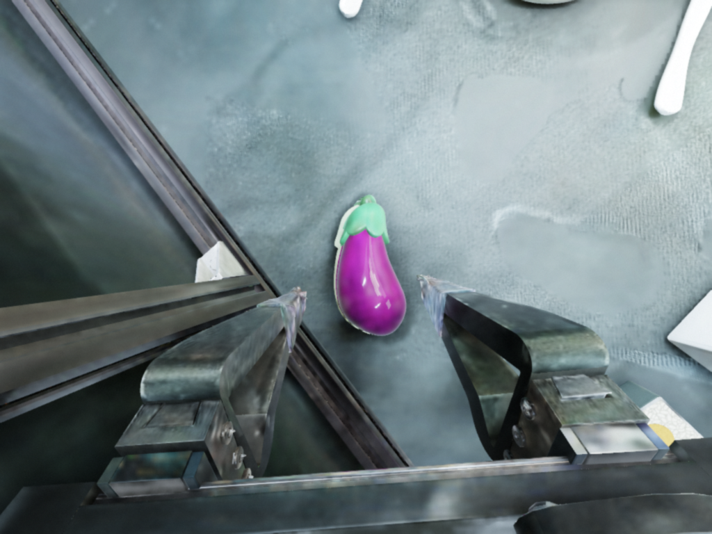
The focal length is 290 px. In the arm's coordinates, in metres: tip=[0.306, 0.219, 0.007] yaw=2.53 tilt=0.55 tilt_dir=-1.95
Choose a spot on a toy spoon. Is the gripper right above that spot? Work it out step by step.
Toy spoon: at (689, 31)
Where the gripper would land: (362, 285)
Gap right in the image: about 0.186 m
Gap up in the image: about 0.129 m
Image right, in the arm's axes = (cos(yaw), sin(yaw)) = (cos(2.53), sin(2.53)) = (-0.819, 0.574)
Image up, in the arm's axes = (-sin(yaw), cos(yaw)) = (-0.574, -0.819)
Move = gap right * image right + gap up * image up = 0.186 * (-0.819, 0.574) + 0.129 * (-0.574, -0.819) = (-0.226, 0.001) m
Goal = tip + move = (0.306, 0.219) + (-0.226, 0.001) = (0.080, 0.220) m
Length of the move = sqrt((-0.226)^2 + 0.001^2) = 0.226 m
Lined up (within 0.02 m)? 0.226 >= 0.02, so no
